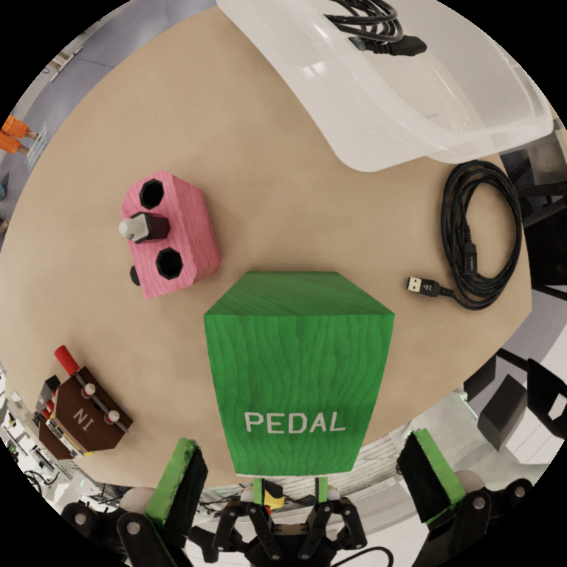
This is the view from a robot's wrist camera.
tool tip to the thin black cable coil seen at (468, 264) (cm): 20.6
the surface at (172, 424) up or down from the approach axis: down
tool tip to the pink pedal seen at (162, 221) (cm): 13.3
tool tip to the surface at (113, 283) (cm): 22.0
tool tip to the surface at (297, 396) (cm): 2.2
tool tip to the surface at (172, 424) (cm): 23.3
